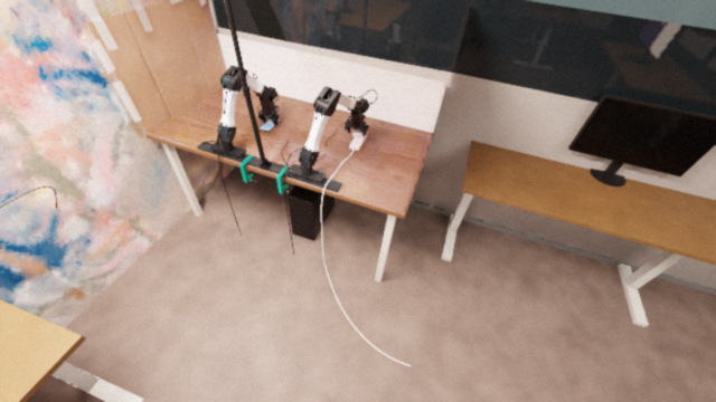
is the surface at (327,34) nearer to camera compared to the surface at (360,208) -> Yes.
i need the depth for the surface at (129,241)
Tell me briefly. -> Approximately 6.7 feet.
Please tell me the depth of the surface at (714,94) as seen from the camera. Tell me briefly. -> Approximately 5.0 feet.
How far back from the lens is the surface at (93,281)? Answer in a sentence. -> Its depth is about 6.2 feet.
Which is at a greater distance from the camera, the surface at (39,345) or the surface at (461,162)? Tell me briefly. -> The surface at (461,162), I'd say.
need distance the surface at (39,345) to the surface at (461,162)
Answer in a sentence. -> I get 7.7 feet.
